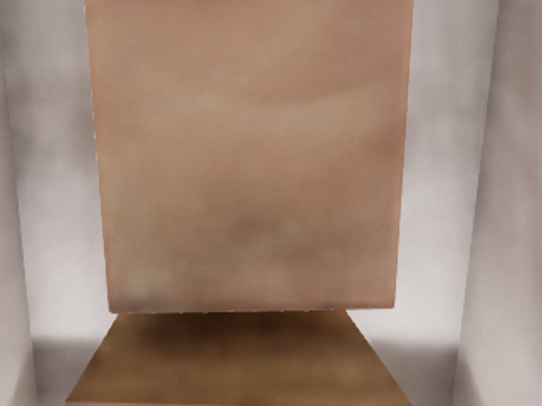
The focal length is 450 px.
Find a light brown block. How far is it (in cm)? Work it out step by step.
Position in the image: (282, 208)
Endpoints: (96, 151), (404, 143)
Span in pixels = √((404 - 96)² + (151 - 143)²) = 308 px
Real span ≈ 5.6 cm
Distance = focal length · real span / span in pixels = 450 · 5.6 / 308 = 8.2 cm
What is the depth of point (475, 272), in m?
0.143
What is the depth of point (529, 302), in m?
0.117
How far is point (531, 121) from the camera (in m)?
0.117
